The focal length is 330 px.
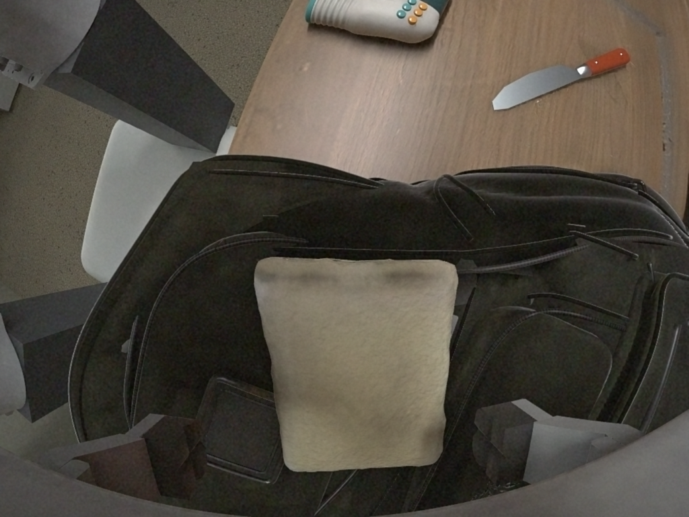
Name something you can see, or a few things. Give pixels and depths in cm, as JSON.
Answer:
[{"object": "red handled knife", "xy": [531, 90], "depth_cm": 24.6}]

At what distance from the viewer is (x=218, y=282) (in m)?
0.139

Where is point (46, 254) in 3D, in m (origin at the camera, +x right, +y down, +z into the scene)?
(-1.461, -0.021, 1.177)

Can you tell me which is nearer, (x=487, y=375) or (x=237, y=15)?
(x=487, y=375)

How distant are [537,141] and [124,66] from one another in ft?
1.753

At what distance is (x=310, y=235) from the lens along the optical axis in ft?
0.488

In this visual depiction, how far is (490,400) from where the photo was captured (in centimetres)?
14.0

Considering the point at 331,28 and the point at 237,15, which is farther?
the point at 237,15

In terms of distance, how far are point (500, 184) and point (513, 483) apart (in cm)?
16.0

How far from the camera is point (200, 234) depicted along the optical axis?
0.473 feet

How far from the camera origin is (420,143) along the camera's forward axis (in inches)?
10.13

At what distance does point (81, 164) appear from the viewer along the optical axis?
114.1 centimetres

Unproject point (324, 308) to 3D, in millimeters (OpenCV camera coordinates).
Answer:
(-8, 20, 129)

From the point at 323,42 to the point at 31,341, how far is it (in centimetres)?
52.2

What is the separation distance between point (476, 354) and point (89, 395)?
198mm

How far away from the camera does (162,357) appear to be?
134mm

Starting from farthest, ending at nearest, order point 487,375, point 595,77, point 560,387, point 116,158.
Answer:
point 116,158, point 595,77, point 487,375, point 560,387

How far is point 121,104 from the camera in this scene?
408 mm
